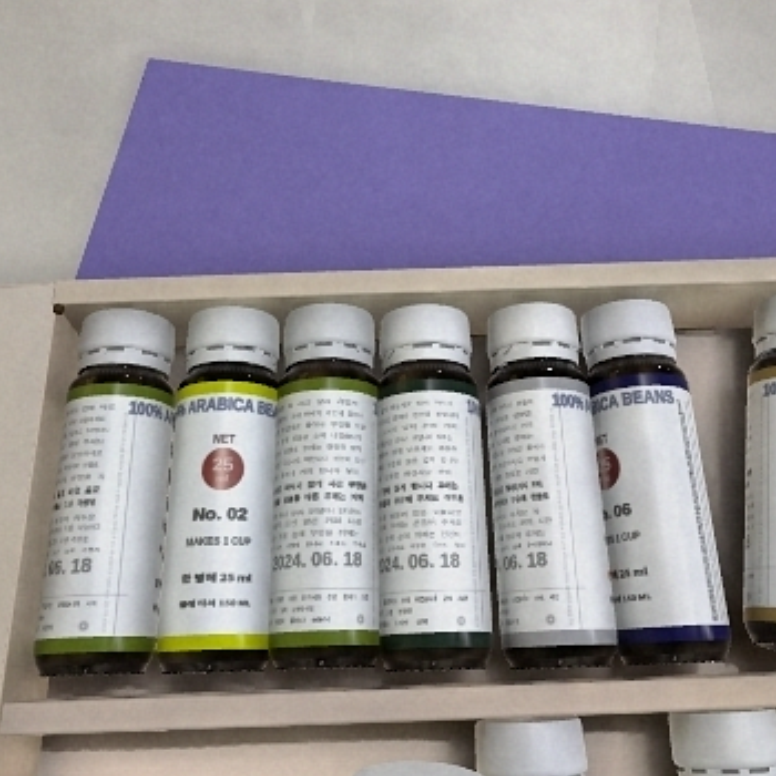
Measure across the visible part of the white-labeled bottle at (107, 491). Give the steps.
True size ≈ 6.4 cm
Edges: (92, 676), (118, 363)
Size in pixels = √((118 - 92)² + (676 - 363)²) = 314 px
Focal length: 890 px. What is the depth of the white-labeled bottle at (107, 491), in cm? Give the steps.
Distance = focal length × true size / size in pixels = 890 × 6.4 / 314 = 18.1 cm
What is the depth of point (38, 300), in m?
0.205
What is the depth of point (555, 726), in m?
0.172
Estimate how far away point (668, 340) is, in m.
0.207
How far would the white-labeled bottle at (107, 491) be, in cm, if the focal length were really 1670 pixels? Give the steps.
Distance = focal length × true size / size in pixels = 1670 × 6.4 / 314 = 34.0 cm
